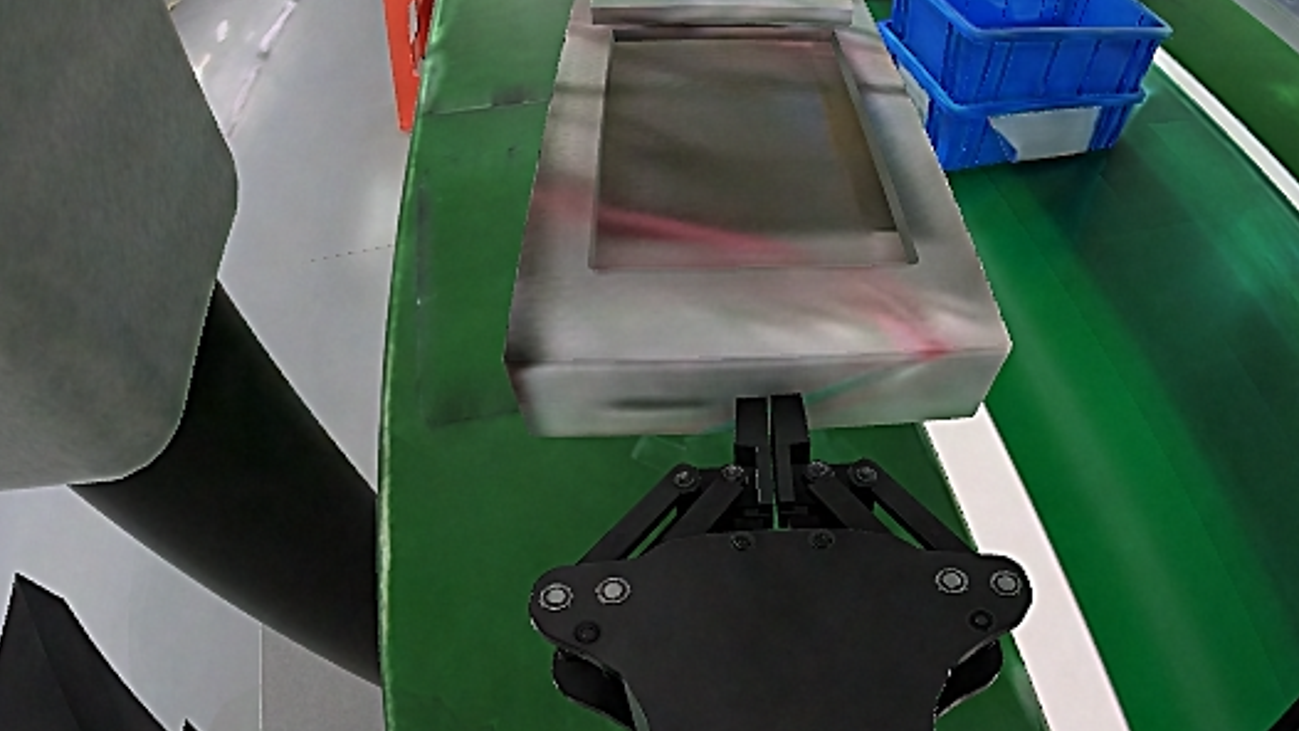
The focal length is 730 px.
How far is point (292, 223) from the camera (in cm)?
159.1
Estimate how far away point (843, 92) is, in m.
0.247
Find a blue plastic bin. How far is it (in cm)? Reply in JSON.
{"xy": [964, 38], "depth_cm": 45.8}
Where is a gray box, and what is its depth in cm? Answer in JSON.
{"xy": [650, 309], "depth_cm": 17.3}
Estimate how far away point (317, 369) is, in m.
1.307
